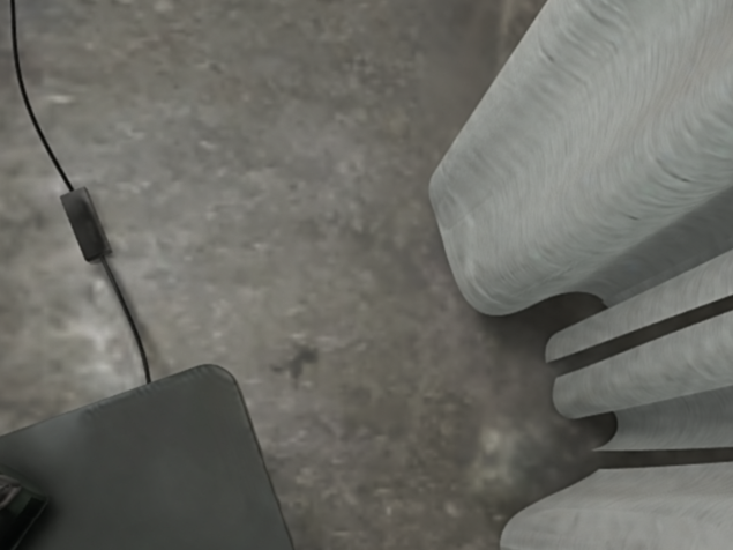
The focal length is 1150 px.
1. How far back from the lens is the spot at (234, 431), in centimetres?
65.9
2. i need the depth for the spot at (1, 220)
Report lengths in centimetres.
148.0
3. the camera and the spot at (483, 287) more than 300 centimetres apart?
No.
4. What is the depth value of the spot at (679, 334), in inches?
35.4
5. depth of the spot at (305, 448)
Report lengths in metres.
1.442
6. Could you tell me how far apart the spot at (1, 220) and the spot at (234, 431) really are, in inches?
36.4
